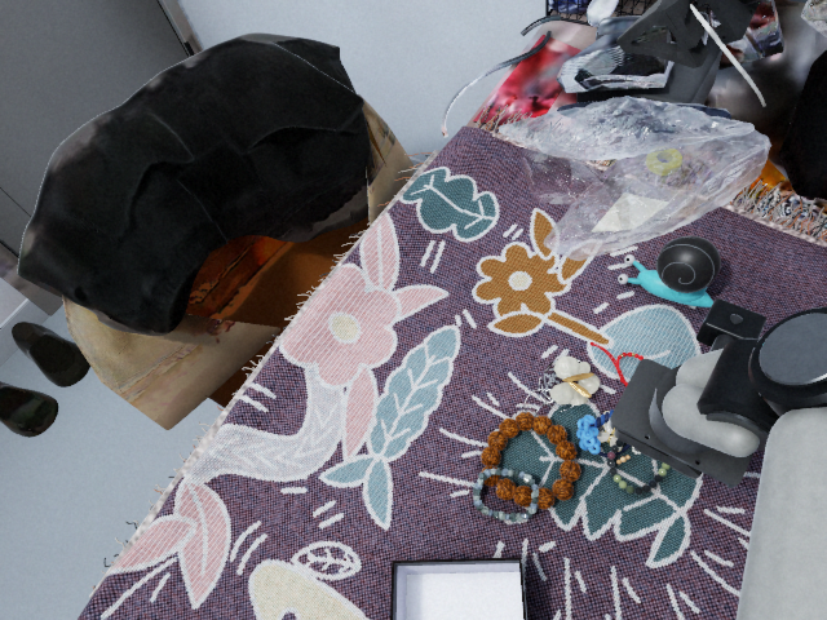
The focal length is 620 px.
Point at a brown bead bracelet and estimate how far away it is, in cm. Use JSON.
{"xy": [491, 456], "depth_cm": 62.7}
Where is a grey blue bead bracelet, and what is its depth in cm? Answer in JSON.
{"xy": [518, 516], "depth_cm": 60.4}
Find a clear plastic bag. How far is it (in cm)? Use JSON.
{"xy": [693, 168], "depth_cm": 69.1}
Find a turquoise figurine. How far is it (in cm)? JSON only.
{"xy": [680, 280], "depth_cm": 64.3}
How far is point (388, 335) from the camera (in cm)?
75.0
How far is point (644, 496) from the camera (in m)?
0.60
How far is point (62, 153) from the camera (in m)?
0.78
